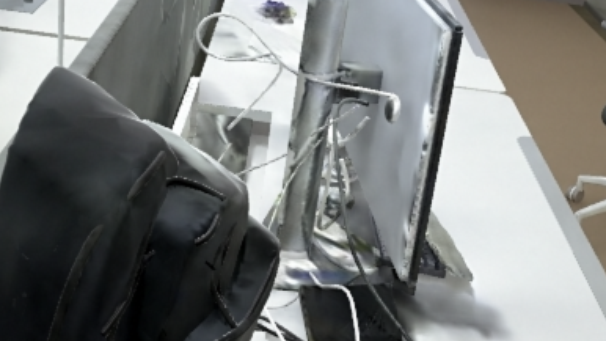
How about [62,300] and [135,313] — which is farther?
[135,313]

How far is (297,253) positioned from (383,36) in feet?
1.18

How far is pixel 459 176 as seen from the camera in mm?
2071

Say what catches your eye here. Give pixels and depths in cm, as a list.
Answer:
- black backpack (112,275): 70.2 cm

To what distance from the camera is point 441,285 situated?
1.63 metres

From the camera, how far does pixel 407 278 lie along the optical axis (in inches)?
56.16

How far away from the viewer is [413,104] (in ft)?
4.64

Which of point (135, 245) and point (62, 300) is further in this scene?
point (135, 245)

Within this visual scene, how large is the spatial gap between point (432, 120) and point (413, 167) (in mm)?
84

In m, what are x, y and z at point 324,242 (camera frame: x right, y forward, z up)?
(0.035, 1.701, -0.118)

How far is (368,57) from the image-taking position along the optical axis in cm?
169.2

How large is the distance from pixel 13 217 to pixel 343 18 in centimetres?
84.6

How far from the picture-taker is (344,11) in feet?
4.92

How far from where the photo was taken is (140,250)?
2.416 feet

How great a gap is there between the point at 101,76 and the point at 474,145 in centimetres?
121.0

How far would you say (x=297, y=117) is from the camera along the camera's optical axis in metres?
1.55

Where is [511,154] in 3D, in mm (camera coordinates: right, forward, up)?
(448, 2229, 34)

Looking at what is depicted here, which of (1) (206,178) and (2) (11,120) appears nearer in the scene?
(1) (206,178)
